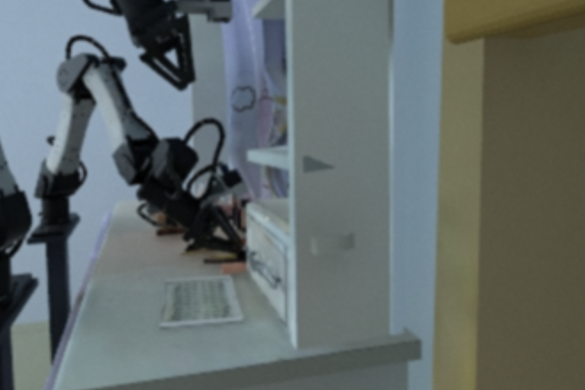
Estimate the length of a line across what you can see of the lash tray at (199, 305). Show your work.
True size ≈ 10.4 cm
Edges: (161, 304), (237, 298)
Size in the image = √((237 − 161)² + (304 − 298)²) = 76 px
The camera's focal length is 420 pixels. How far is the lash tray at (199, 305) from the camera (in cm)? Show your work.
Depth = focal length × true size ÷ size in the image = 420 × 10.4 ÷ 76 = 57.5 cm
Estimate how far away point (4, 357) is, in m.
0.568
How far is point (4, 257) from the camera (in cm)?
56.8
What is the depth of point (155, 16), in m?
0.507
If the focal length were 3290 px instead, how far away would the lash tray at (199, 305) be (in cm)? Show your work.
Depth = focal length × true size ÷ size in the image = 3290 × 10.4 ÷ 76 = 450.2 cm
